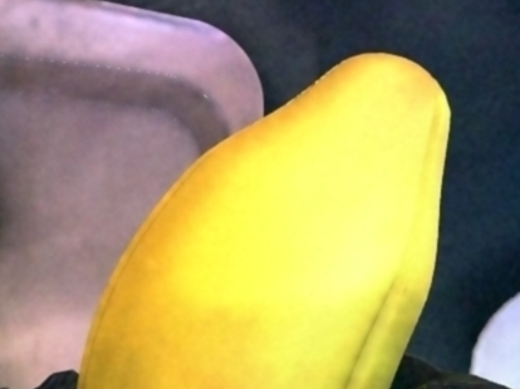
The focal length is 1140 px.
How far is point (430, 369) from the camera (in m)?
0.14
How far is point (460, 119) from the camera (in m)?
0.26
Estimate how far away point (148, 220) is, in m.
0.14
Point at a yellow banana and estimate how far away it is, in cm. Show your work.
Position in the image: (292, 346)
Edges: (128, 245), (432, 277)
Size in the image = sqrt((432 - 128)^2 + (277 - 245)^2) = 306 px
True size ≈ 3.5 cm
Depth = focal length * true size / size in the image = 1140 * 3.5 / 306 = 13.0 cm
